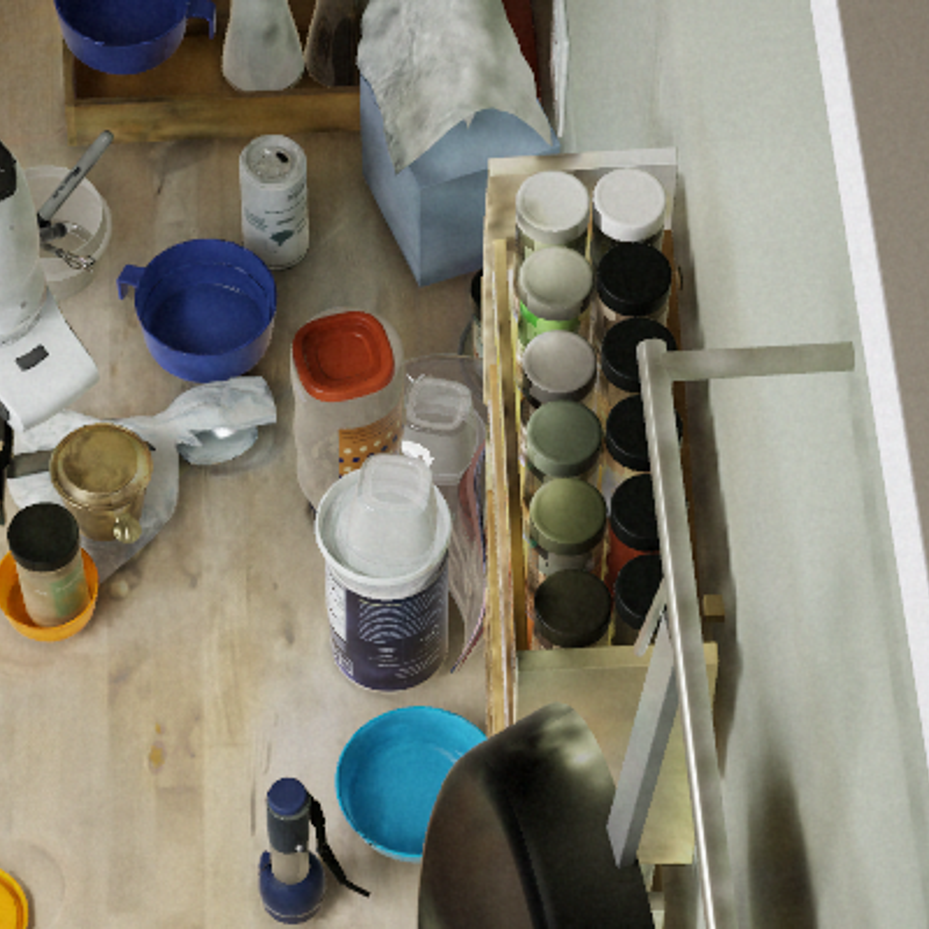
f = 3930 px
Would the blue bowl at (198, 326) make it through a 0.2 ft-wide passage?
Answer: No.
